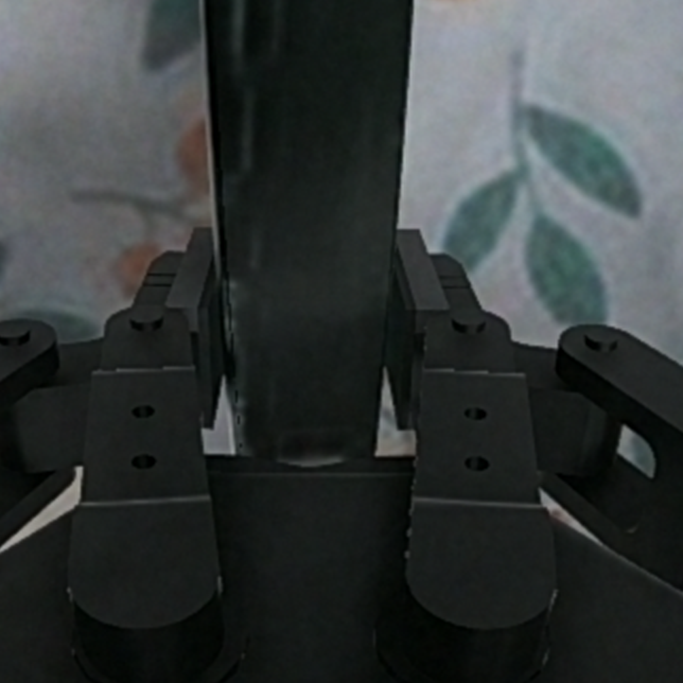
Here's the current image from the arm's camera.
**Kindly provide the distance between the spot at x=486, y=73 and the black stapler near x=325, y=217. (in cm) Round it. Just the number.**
11

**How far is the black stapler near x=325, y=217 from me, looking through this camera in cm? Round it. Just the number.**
12

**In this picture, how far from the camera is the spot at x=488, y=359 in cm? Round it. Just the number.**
11

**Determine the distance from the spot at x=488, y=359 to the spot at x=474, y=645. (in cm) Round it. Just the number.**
5

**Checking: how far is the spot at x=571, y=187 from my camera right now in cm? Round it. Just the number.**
22

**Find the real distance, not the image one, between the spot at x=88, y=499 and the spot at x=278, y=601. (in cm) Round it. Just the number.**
2

